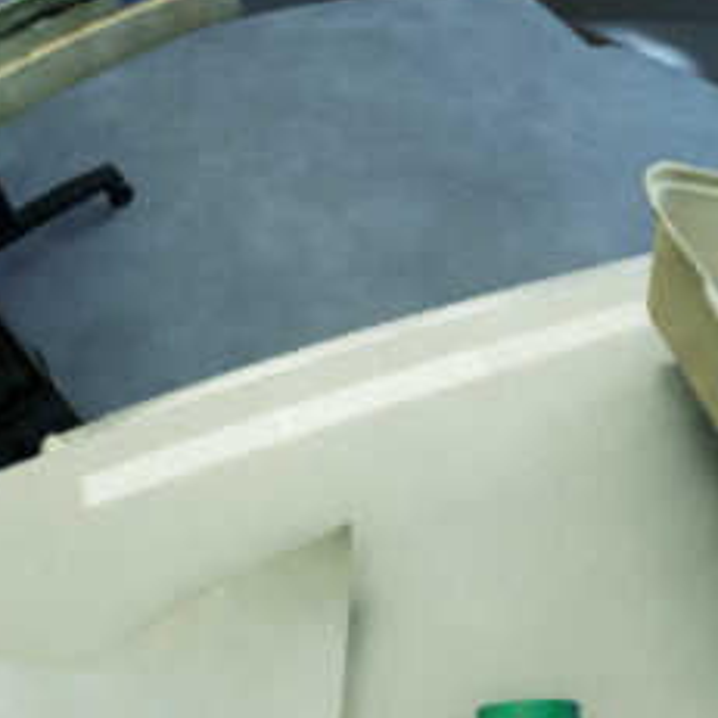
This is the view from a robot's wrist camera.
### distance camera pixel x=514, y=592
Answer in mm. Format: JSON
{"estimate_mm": 183}

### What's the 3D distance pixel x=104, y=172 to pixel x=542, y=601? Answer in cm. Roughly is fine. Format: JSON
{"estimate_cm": 153}

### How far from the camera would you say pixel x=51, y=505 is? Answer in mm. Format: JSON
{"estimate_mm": 203}

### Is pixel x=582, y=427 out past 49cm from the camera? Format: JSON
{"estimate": false}

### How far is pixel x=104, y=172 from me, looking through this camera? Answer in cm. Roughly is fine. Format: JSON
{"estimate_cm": 145}

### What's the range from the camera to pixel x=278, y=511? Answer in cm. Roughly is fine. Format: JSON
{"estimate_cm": 20}

